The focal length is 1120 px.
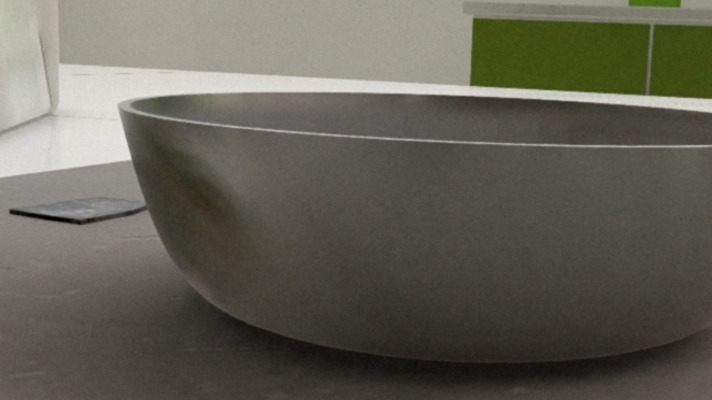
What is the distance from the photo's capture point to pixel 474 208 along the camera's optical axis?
110 mm

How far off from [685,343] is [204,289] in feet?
0.198

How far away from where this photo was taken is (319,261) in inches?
4.63

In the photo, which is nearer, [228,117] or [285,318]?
[285,318]

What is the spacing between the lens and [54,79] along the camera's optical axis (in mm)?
512

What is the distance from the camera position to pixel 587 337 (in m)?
0.120

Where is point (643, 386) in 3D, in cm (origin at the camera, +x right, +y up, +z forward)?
(3.2, -2.1, 12.1)

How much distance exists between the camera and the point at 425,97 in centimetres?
19.8

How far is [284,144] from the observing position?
0.114m

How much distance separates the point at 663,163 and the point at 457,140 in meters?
0.087

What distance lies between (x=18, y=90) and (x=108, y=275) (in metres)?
0.286

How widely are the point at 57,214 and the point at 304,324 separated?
106 mm

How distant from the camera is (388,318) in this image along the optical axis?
0.119m

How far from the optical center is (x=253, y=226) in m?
0.120

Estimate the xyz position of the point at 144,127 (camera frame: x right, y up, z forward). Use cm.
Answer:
(-2.4, 0.8, 13.0)
